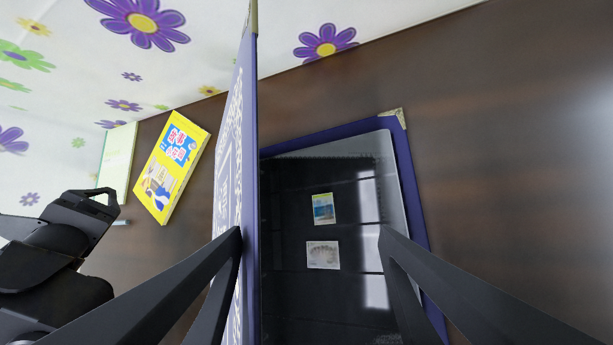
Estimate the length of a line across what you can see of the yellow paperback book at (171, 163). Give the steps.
Real span ≈ 20.7 cm
Edge pixels: (148, 210), (192, 121)
Span in pixels = √((192 − 148)² + (210 − 121)²) = 99 px
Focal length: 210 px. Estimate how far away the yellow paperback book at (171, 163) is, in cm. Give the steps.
Distance = focal length × real span ÷ span in pixels = 210 × 20.7 ÷ 99 = 43.9 cm
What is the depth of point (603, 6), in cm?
21.0
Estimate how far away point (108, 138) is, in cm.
59.6
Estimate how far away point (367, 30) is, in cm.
29.6
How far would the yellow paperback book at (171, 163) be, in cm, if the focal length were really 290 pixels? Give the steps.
Distance = focal length × real span ÷ span in pixels = 290 × 20.7 ÷ 99 = 60.6 cm
